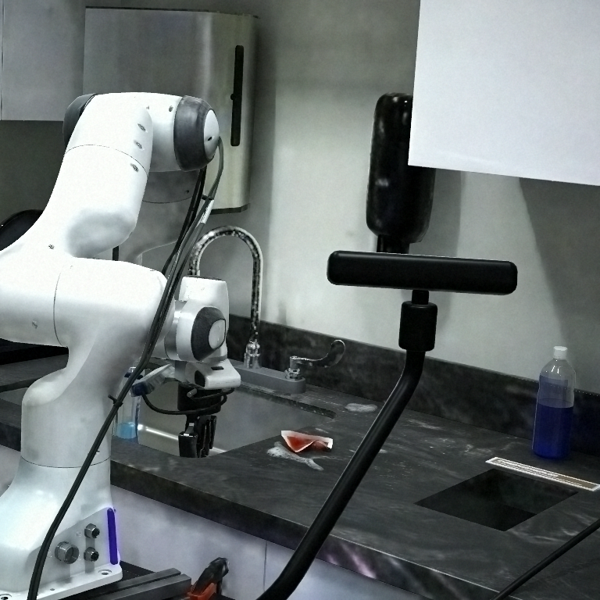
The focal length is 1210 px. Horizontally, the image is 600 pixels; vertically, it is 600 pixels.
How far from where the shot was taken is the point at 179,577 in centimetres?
154.3

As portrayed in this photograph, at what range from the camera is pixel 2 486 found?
1.985 metres

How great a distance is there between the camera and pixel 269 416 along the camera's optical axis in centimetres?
224.2

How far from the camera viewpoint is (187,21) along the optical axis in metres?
2.191

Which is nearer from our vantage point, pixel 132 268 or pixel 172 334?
pixel 132 268

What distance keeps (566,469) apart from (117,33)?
1.164 metres

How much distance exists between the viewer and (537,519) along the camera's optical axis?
1.660 meters

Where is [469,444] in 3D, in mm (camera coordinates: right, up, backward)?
(282, -239, -1997)

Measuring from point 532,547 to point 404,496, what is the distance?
0.226 meters

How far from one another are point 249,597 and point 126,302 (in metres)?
0.504

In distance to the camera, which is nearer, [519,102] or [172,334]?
[519,102]

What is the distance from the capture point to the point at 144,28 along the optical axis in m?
2.258

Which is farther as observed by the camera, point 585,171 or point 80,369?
point 585,171

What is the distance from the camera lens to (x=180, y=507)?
172.5cm

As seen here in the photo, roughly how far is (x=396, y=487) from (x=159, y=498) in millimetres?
344

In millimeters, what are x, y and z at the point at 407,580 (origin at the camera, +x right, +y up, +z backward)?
(133, -348, -1493)

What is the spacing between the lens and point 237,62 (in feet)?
7.329

